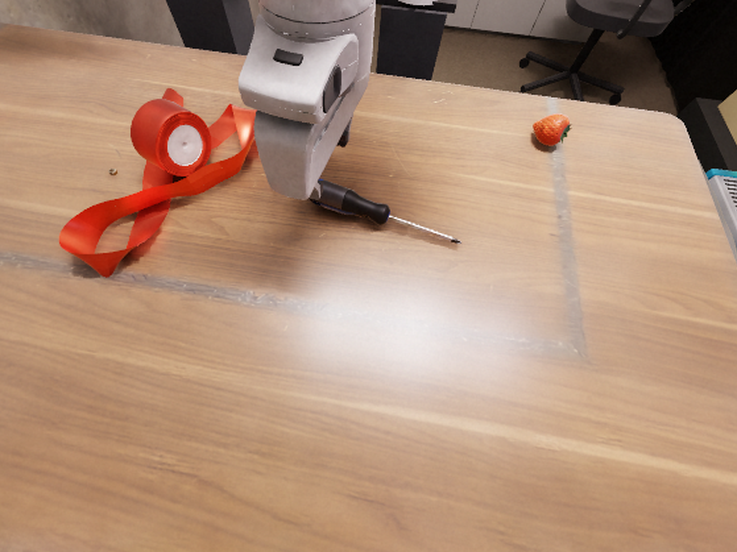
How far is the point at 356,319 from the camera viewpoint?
0.360 meters

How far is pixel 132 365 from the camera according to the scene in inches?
12.52

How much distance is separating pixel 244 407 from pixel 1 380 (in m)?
0.260

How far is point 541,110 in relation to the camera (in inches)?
21.97

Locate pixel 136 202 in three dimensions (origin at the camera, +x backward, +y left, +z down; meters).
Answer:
(-0.392, 0.302, -0.094)

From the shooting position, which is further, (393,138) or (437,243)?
(393,138)

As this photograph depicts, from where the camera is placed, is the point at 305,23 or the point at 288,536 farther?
the point at 288,536

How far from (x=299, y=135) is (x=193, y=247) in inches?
9.39

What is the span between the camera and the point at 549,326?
1.223 ft

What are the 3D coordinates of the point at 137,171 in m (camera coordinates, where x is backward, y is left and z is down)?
(-0.443, 0.337, -0.150)

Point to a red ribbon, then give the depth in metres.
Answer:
(152, 125), 0.372 metres

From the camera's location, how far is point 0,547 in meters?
0.241

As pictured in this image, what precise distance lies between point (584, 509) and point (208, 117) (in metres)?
0.695

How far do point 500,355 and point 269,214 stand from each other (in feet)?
1.117

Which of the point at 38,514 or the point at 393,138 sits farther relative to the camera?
the point at 393,138

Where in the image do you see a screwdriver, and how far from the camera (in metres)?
(331, 198), 0.404 metres

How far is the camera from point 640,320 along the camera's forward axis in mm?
384

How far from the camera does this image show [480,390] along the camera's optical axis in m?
0.332

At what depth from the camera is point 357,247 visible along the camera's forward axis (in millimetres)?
407
